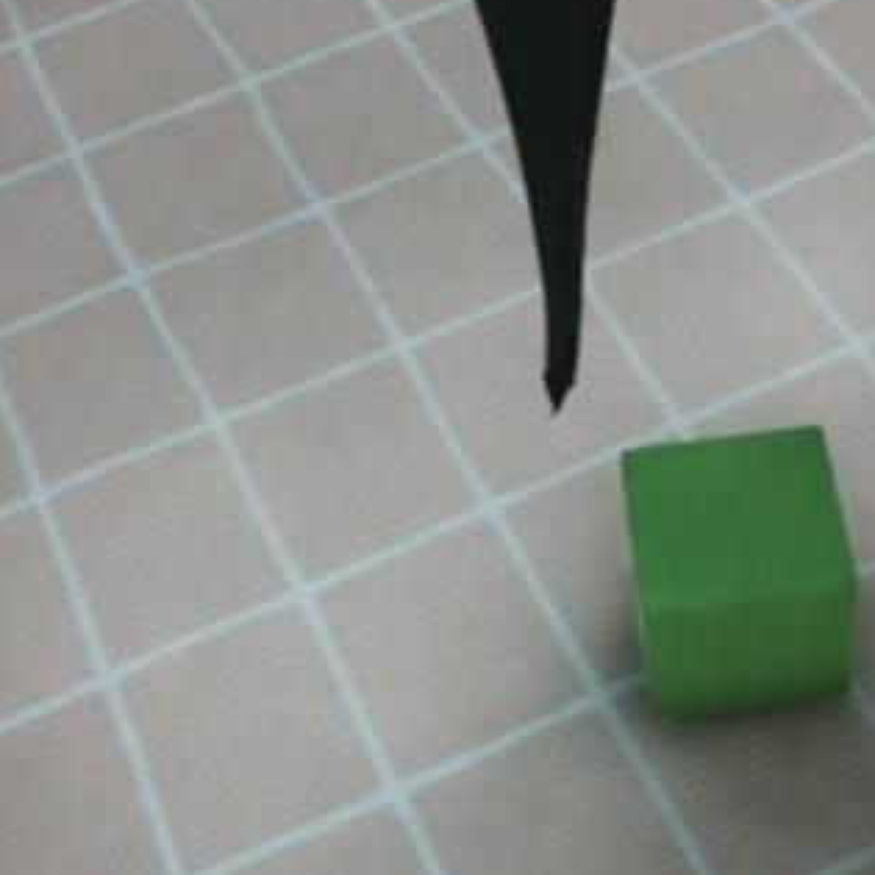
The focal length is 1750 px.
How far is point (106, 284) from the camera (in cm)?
37.5
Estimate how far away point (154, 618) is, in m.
0.32
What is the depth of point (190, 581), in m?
0.33
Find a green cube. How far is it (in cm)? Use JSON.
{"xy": [751, 520], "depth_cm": 27.8}
